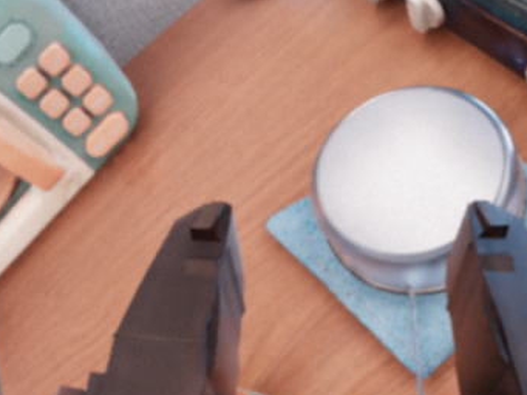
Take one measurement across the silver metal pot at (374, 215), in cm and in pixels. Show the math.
True size ≈ 8.9 cm
Opposite edges: (354, 275), (526, 178)
Size in the image = √((526 − 354)² + (275 − 178)²) = 197 px
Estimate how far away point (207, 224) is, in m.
0.084
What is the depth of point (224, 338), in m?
0.078
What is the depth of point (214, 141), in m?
0.308
